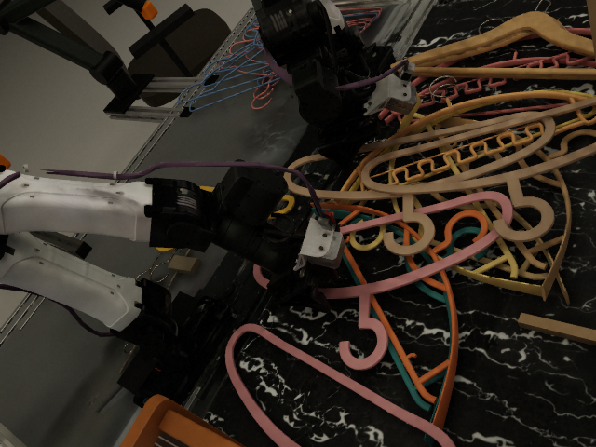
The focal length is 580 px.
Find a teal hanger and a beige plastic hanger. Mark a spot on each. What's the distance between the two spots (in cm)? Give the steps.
Teal hanger: pixel (427, 406), depth ≈ 69.1 cm
Beige plastic hanger: pixel (538, 169), depth ≈ 76.5 cm
Offset across the image ≈ 33.0 cm
Depth offset = 76.5 − 69.1 = 7.4 cm
Distance = √(offset across the image² + depth offset²) = √(33.0² + 7.4²) = 33.8 cm
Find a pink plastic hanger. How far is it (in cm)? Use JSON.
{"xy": [434, 432], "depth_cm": 64.6}
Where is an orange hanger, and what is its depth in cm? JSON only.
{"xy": [449, 363], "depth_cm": 68.9}
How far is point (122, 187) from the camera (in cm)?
69.5
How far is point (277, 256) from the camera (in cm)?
75.0
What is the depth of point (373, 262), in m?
0.884
